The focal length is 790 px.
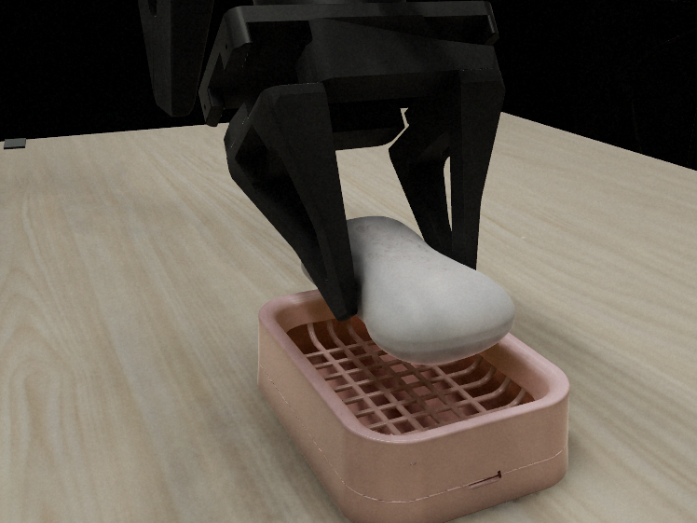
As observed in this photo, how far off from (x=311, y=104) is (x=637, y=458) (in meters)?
0.169

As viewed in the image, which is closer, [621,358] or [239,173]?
[239,173]

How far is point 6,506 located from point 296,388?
10.2cm

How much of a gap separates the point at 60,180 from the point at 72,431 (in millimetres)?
378

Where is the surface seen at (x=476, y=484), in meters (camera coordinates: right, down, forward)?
(0.041, 0.071, 0.248)

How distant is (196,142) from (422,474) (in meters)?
0.578

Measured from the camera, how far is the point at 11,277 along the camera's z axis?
446 millimetres

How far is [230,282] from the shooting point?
17.13 inches

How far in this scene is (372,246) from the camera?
286 millimetres

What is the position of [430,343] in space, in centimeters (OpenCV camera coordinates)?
(2.5, 2.6, 24.4)

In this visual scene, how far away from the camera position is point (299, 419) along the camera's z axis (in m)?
0.282

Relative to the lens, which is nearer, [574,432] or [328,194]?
[328,194]

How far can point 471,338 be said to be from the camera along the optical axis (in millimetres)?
248

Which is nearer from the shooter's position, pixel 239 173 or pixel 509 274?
pixel 239 173

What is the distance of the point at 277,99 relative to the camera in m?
0.251

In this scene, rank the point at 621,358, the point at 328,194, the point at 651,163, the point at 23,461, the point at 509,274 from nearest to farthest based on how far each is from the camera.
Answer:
the point at 328,194, the point at 23,461, the point at 621,358, the point at 509,274, the point at 651,163

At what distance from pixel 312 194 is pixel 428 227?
0.066 meters

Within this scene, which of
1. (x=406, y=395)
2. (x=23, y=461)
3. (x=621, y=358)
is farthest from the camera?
(x=621, y=358)

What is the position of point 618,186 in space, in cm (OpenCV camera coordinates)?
(21.1, -5.8, 60.9)

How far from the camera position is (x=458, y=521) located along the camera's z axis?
0.814 feet

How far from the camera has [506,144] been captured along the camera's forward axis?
2.460ft

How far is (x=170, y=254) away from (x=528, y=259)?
214 millimetres

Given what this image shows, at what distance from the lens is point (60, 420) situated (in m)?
0.307
